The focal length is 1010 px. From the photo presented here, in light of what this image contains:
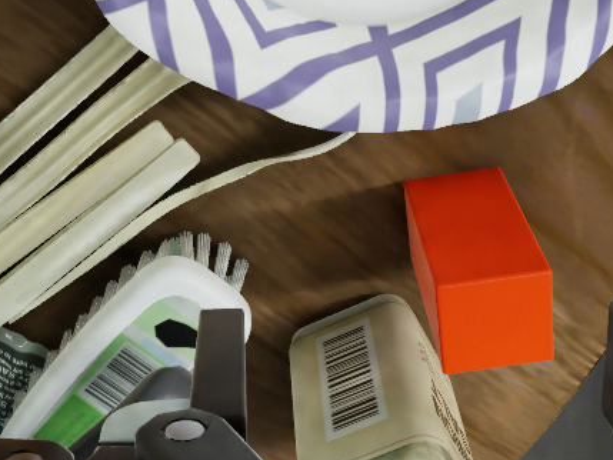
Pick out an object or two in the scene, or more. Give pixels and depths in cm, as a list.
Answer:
- plastic fork (217, 182): 29.5 cm
- red block (470, 253): 26.8 cm
- disposable utensil (37, 227): 30.2 cm

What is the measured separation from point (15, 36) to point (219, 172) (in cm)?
7.2

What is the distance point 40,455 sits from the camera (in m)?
0.12

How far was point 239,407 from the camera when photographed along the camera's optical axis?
0.431 feet

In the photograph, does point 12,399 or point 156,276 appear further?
point 12,399

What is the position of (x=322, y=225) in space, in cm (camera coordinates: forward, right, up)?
(31.5, 0.5, 0.2)

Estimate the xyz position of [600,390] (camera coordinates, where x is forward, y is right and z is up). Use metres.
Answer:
(1.244, 0.353, -0.192)

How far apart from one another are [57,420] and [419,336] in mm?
115

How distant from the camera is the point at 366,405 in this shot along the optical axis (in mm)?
287

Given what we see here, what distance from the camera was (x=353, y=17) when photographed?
10.48 inches

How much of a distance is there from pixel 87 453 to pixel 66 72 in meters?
0.10

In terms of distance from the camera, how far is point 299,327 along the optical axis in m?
0.34

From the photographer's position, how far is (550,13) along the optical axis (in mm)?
252

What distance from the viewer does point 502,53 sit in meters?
0.25

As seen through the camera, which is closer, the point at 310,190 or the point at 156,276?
the point at 156,276

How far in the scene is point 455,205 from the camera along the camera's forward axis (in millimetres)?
291

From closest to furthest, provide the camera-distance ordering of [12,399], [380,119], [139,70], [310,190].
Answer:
[380,119] < [139,70] < [310,190] < [12,399]

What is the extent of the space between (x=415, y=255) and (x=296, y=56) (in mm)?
86
